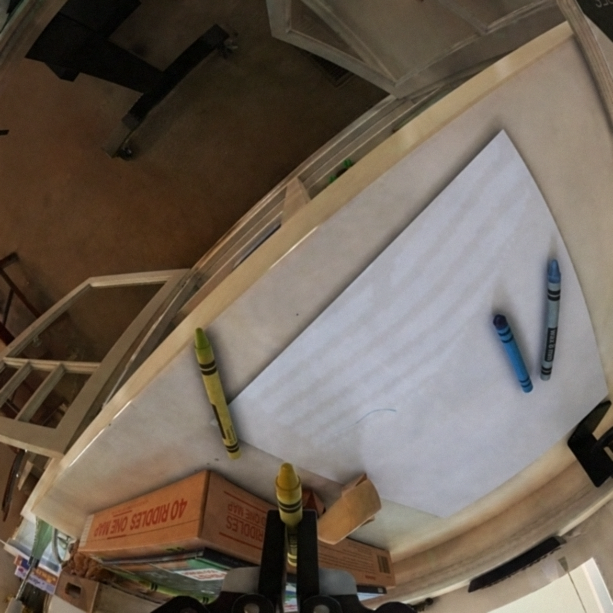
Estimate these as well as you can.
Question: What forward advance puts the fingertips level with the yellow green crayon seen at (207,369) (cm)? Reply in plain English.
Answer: 5.2 cm more.

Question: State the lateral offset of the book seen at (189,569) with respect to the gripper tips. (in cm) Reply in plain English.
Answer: About 8.2 cm to the left.

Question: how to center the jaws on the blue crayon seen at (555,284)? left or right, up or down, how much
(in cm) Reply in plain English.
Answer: Roughly 14.1 cm to the right and 8.8 cm up.

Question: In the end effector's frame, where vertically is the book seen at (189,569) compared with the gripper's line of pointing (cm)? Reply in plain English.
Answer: Jog 12.1 cm down.

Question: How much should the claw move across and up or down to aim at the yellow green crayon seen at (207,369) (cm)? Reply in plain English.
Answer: 4.2 cm to the left and 4.5 cm up should do it.

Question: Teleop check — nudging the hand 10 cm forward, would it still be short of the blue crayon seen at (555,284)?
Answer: No.

